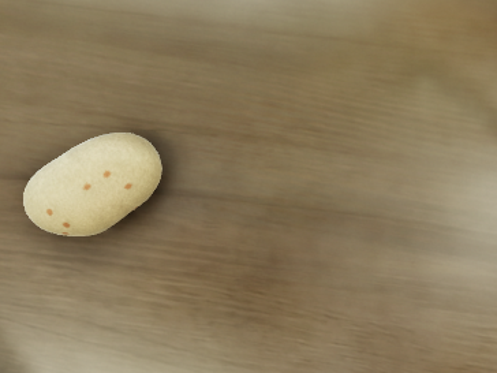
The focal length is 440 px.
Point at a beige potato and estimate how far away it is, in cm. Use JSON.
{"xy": [83, 187], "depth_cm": 18.8}
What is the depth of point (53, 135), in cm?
22.9
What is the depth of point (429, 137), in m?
0.236
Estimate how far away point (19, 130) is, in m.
0.229
